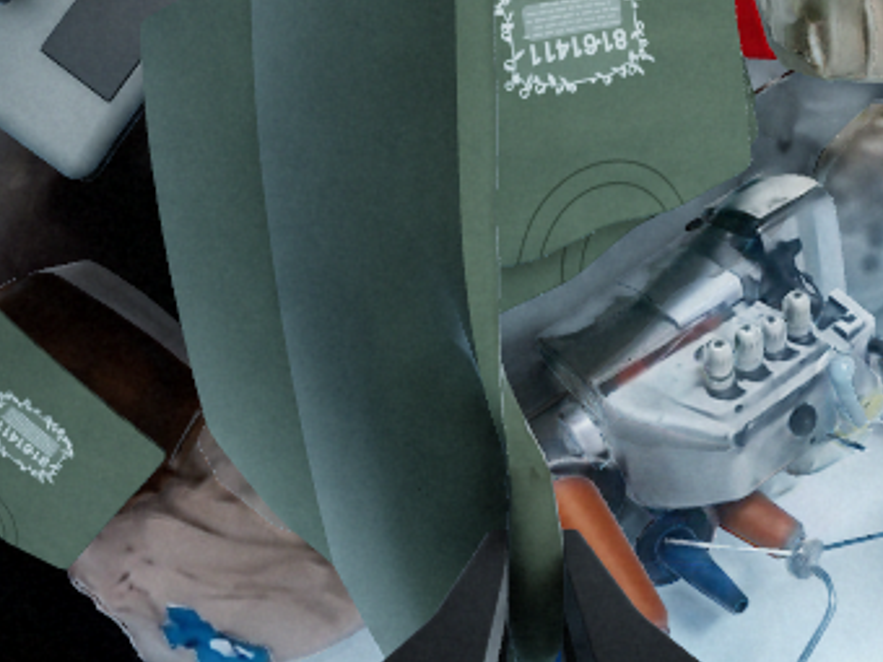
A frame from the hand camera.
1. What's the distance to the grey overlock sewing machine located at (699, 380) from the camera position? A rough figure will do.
Close to 21 inches.
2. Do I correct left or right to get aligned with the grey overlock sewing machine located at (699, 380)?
It's right for the grey overlock sewing machine located at (699, 380).
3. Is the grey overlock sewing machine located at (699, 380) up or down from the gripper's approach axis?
In the end effector's frame, the vertical direction toward the grey overlock sewing machine located at (699, 380) is down.
